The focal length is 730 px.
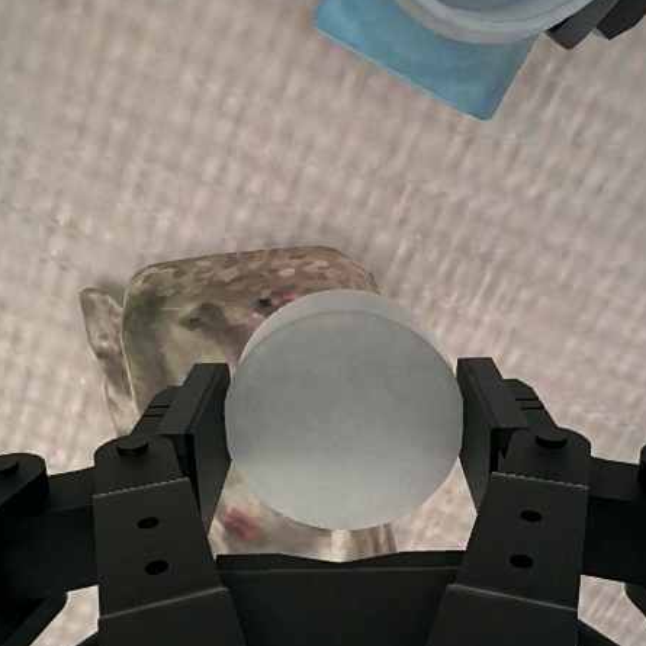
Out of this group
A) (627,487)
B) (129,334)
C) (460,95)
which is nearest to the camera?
(627,487)

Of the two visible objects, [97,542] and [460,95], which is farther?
[460,95]

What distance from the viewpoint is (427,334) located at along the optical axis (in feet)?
0.494

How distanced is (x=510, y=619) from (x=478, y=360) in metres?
0.089

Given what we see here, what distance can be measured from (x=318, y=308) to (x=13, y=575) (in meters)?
0.072

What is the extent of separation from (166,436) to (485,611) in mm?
70

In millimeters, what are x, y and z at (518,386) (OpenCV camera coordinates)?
(40, 13, 146)

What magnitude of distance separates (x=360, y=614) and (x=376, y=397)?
0.072m

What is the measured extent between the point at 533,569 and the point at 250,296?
0.162 m

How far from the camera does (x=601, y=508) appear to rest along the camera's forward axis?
106 mm

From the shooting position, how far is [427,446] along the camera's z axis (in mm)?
151

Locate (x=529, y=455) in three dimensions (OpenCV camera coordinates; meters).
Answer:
(0.031, 0.020, 0.108)

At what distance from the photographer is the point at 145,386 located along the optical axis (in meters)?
0.242

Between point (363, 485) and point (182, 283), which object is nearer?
point (363, 485)

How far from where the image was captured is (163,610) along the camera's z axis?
0.220ft

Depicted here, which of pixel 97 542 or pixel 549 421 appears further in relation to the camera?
pixel 549 421

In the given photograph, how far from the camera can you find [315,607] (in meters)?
0.079

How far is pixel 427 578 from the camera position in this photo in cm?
8.3

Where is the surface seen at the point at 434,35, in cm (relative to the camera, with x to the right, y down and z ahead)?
(2.8, -7.1, 17.9)

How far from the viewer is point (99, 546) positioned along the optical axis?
81 mm

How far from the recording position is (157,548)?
81 mm

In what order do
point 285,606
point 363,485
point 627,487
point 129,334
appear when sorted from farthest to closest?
point 129,334 > point 363,485 > point 627,487 > point 285,606
